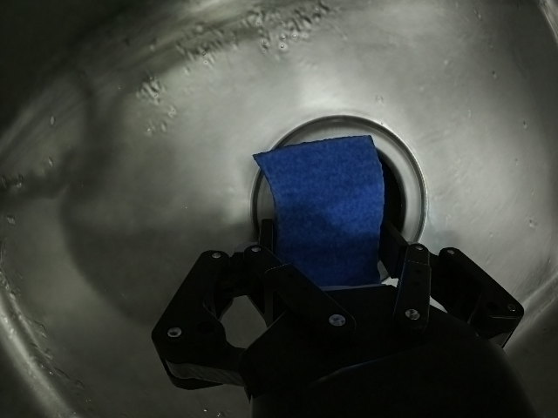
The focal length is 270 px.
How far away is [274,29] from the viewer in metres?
0.141

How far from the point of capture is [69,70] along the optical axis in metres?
0.129

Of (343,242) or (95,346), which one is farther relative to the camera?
(95,346)

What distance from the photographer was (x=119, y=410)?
180 mm

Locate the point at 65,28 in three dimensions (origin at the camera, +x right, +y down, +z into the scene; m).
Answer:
(-0.140, -0.118, 0.105)

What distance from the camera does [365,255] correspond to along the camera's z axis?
0.488 feet

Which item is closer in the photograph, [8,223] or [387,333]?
[387,333]

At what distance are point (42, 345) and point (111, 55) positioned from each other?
277 mm

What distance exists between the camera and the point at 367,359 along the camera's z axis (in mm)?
65

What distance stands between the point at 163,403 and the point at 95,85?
0.864ft

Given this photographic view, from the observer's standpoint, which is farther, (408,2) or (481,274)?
(408,2)

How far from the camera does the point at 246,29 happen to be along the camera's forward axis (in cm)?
13.9

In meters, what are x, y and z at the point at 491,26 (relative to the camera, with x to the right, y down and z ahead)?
(0.183, -0.158, 0.138)

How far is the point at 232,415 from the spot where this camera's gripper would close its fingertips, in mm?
179

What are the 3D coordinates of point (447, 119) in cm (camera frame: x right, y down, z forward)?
(12.0, -6.4, 15.6)

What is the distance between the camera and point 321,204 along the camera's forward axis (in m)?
0.145

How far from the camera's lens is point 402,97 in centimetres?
15.4

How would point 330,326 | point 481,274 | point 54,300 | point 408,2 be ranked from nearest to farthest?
point 330,326 → point 481,274 → point 408,2 → point 54,300

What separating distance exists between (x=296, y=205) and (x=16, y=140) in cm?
23.7

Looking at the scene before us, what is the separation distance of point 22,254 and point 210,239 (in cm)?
18.9

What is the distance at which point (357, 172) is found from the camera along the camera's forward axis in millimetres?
144

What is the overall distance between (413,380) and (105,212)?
190 mm

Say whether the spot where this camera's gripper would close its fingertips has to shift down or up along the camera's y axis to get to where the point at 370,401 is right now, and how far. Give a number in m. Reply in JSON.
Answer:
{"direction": "down", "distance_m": 0.018}

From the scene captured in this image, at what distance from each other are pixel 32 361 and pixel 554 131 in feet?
1.916

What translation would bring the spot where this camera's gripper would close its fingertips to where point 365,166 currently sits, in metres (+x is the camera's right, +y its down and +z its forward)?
(0.019, -0.037, -0.030)

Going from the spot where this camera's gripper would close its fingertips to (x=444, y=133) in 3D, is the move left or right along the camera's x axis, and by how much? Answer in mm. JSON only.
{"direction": "right", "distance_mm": 87}

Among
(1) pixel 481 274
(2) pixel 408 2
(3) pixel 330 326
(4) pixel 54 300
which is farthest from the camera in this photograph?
(4) pixel 54 300
